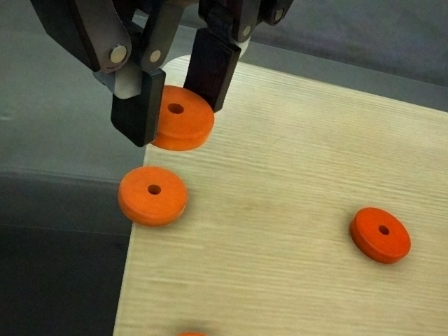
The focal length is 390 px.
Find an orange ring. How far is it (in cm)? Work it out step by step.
Position in the image: (148, 190)
Opposite edges: (118, 196), (187, 196)
Apparent size = 187 − 118 = 69 px
Actual size ≈ 3.7 cm
Distance = focal length × actual size / apparent size = 390 × 3.7 / 69 = 20.9 cm
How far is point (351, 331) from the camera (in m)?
0.195
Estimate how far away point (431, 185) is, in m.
0.304
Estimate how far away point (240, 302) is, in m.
0.189
